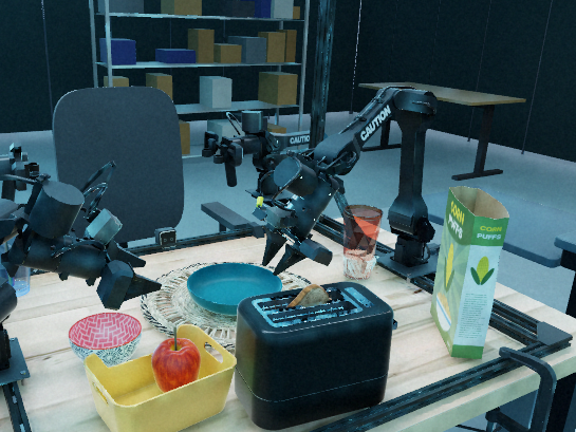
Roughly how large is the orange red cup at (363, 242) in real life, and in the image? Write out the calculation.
Physical span ≈ 17.2 cm
Edges: (363, 204), (363, 279)
Span in pixels = 279 - 204 = 75 px
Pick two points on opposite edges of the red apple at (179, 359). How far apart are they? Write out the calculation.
Physical span ≈ 8.1 cm
Edges: (156, 384), (194, 344)
Span in pixels = √((194 - 156)² + (384 - 344)²) = 55 px
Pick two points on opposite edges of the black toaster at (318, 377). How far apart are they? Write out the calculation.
Physical span ≈ 16.6 cm
Edges: (307, 304), (325, 418)
Span in pixels = √((325 - 307)² + (418 - 304)²) = 115 px
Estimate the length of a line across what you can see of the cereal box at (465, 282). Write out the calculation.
Physical span ≈ 31.1 cm
Edges: (454, 356), (481, 190)
Span in pixels = √((481 - 454)² + (356 - 190)²) = 168 px
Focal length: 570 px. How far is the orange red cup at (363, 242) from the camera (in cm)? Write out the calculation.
Depth = focal length × physical span / span in pixels = 570 × 17.2 / 75 = 130.7 cm
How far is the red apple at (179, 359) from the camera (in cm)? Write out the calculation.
Depth = focal length × physical span / span in pixels = 570 × 8.1 / 55 = 83.9 cm
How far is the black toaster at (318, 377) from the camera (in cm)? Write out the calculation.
Depth = focal length × physical span / span in pixels = 570 × 16.6 / 115 = 82.3 cm
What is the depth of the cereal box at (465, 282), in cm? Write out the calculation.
Depth = focal length × physical span / span in pixels = 570 × 31.1 / 168 = 105.5 cm
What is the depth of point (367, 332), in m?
0.80
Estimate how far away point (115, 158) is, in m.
2.02
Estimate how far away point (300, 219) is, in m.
1.06
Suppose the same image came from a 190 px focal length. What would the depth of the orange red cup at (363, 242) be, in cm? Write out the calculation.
Depth = focal length × physical span / span in pixels = 190 × 17.2 / 75 = 43.6 cm
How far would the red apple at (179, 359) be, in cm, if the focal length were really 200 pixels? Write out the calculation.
Depth = focal length × physical span / span in pixels = 200 × 8.1 / 55 = 29.5 cm
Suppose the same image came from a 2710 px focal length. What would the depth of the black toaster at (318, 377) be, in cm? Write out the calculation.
Depth = focal length × physical span / span in pixels = 2710 × 16.6 / 115 = 391.2 cm
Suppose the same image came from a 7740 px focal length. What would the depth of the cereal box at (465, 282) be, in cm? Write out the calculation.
Depth = focal length × physical span / span in pixels = 7740 × 31.1 / 168 = 1432.8 cm
